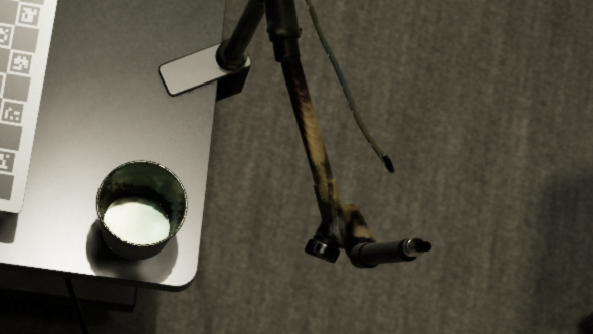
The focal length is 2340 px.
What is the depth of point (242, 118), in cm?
274.7
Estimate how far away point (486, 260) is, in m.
2.694
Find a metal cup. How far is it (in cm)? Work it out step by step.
Position in the image: (139, 201)
Edges: (104, 242), (173, 173)
Apparent size = √((173 - 104)² + (242 - 173)²) = 98 px
Physical size ≈ 8.2 cm
Distance = focal length × physical size / apparent size = 2340 × 8.2 / 98 = 195.8 cm
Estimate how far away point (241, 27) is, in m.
1.871
